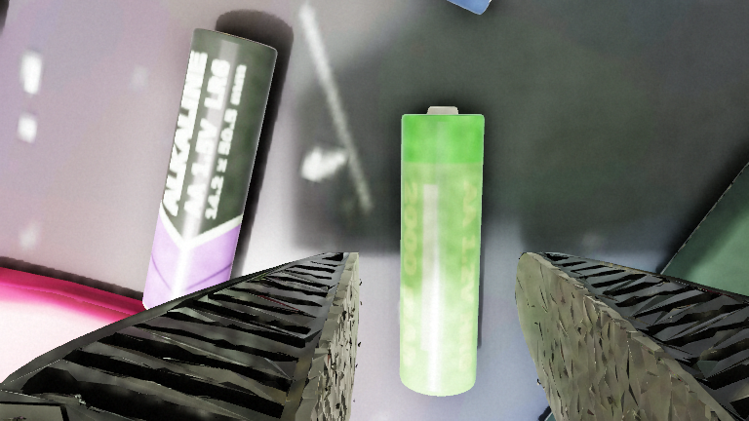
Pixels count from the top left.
Pixel x=501, y=194: how far above or below the gripper axis, as the wrist camera sees it?
=> up by 9 mm
Measured only along the gripper's pointing direction, how far away from the fingertips is pixel x=501, y=194?
=> 18 mm
Figure out if the end effector must move up or down in its own image frame to point at pixel x=546, y=12.
[1] down
[2] up
=> 2
Measure the sideways offset of pixel x=546, y=12 from the jaws.
[1] left by 20 mm
[2] right by 20 mm
=> 2
Shift the hand to face pixel x=137, y=57: how much over and up or down?
[1] right by 54 mm, then down by 34 mm
[2] left by 54 mm, then down by 34 mm
[3] left by 54 mm, then up by 34 mm
[4] right by 54 mm, then up by 34 mm
=> 3
Could you estimate how far pixel x=137, y=57 is from the camera?
[1] 105 mm
[2] 158 mm
=> 1
remaining fingertip advance to pixel x=546, y=12?
=> 23 mm
